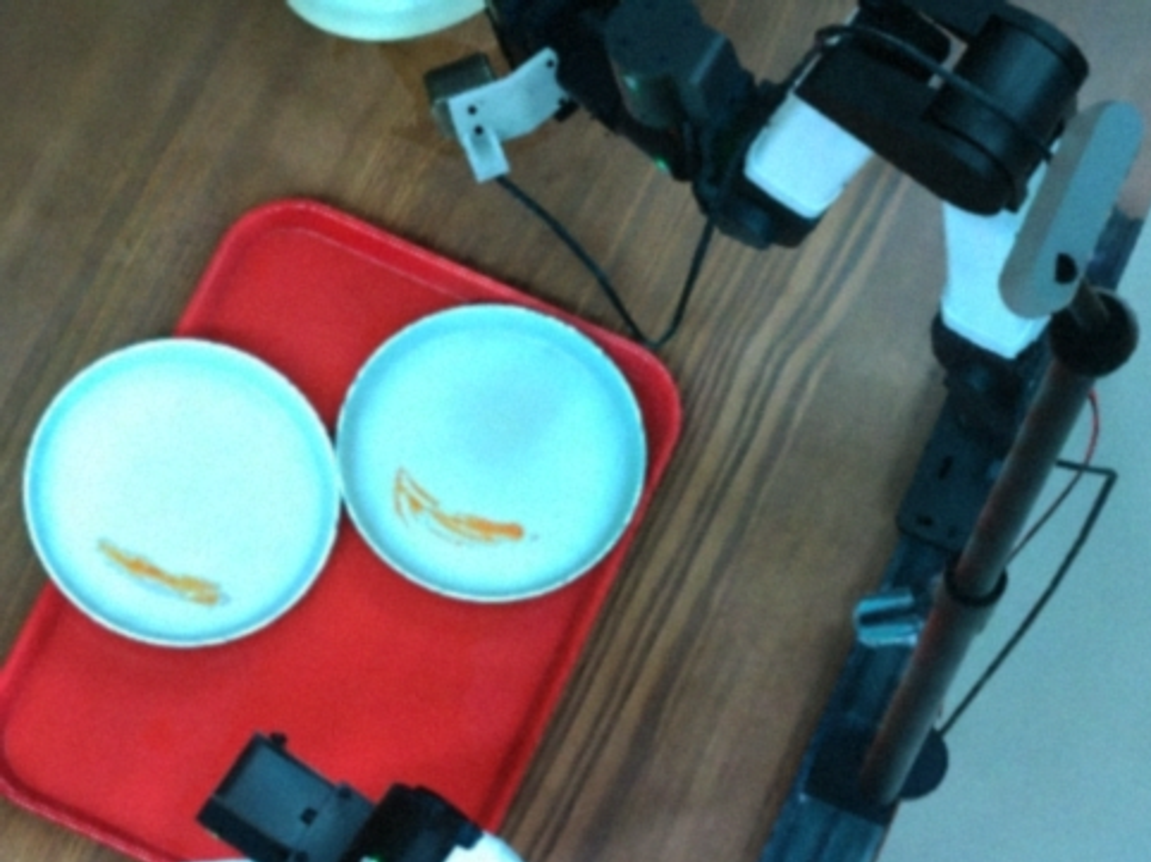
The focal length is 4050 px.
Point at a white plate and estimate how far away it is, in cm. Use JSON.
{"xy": [454, 500], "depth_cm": 241.4}
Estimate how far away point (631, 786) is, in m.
2.38
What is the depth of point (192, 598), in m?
2.38
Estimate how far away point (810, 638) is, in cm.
241.7
